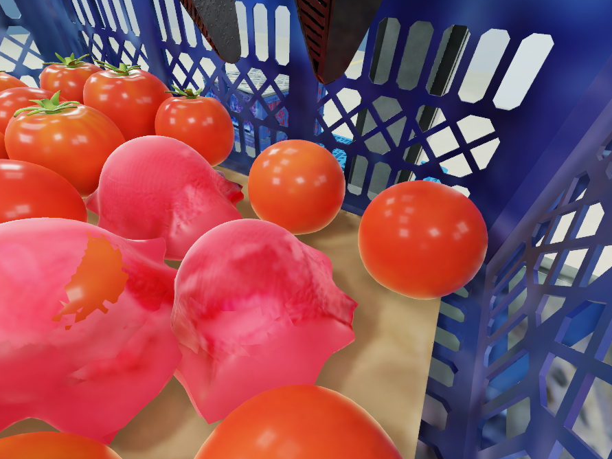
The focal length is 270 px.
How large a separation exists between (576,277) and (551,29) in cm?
11.0

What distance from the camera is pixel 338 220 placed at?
0.20 metres

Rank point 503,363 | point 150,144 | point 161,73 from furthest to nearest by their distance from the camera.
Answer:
point 161,73 → point 150,144 → point 503,363

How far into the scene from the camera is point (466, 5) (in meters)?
0.13

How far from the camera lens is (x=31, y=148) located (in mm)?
152

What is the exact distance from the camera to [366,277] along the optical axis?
15.9cm

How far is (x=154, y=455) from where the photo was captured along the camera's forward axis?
0.09 meters

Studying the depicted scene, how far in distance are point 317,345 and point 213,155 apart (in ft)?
0.56

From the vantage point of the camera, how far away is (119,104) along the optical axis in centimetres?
20.9

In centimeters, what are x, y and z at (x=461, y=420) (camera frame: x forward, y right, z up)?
(11.1, 6.5, -8.1)

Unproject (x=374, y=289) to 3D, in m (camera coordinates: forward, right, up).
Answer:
(0.152, 0.039, -0.035)

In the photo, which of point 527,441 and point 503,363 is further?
point 503,363

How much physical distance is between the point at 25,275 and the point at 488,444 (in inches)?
6.75

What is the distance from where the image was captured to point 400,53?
6.04 inches

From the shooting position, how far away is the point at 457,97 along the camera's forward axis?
15.1cm

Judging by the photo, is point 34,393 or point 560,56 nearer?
point 34,393

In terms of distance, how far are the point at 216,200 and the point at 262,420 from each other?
0.429 ft
